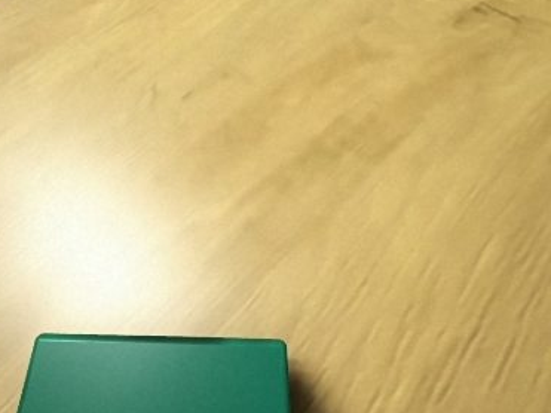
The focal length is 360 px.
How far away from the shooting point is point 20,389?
0.107 metres

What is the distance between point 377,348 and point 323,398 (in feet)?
0.076

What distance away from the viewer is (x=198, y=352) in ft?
0.236

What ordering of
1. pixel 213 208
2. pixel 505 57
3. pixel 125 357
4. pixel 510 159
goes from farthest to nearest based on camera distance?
pixel 505 57, pixel 510 159, pixel 213 208, pixel 125 357

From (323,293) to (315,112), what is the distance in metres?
0.076

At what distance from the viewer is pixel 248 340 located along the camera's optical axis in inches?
2.93

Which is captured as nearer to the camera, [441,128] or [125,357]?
[125,357]

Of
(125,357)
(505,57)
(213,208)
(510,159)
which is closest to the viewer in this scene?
(125,357)

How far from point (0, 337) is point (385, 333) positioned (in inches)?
4.90

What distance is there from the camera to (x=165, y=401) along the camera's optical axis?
0.224 ft

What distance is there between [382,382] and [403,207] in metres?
0.059

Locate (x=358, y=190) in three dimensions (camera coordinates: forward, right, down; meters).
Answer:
(0.146, 0.030, -0.008)

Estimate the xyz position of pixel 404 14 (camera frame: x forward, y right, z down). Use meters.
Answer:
(0.187, 0.066, -0.102)

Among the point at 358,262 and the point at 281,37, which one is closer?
the point at 358,262

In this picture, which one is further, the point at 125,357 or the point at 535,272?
the point at 535,272

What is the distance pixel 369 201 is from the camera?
145 millimetres

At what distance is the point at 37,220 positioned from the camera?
12.5 cm

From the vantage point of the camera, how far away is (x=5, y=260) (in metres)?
0.119

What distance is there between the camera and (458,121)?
0.538 feet

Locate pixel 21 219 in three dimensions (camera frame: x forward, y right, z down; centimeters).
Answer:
(12.4, -9.7, 0.5)

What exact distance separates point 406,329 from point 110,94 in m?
0.147

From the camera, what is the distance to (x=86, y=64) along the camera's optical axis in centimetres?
15.3

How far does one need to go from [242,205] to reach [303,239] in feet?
0.083
